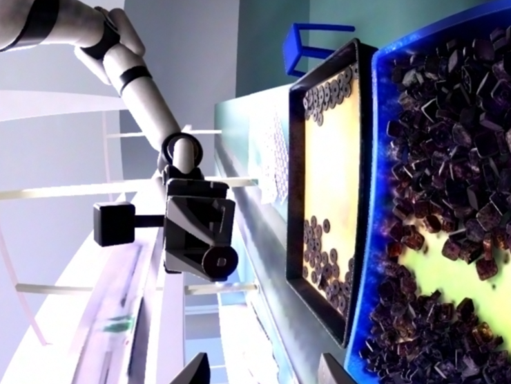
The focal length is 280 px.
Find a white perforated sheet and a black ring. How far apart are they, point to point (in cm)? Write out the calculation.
White perforated sheet: at (270, 179), depth ≈ 98.3 cm
Black ring: at (228, 252), depth ≈ 21.2 cm
Difference across the image ≈ 11.5 cm
Depth difference = 98.3 - 21.2 = 77.1 cm
Straight-line distance = sqrt(difference across the image^2 + depth difference^2) = sqrt(11.5^2 + 77.1^2) = 78.0 cm
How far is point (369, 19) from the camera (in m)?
1.410
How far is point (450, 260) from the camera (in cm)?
25.1
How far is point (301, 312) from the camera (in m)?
0.736
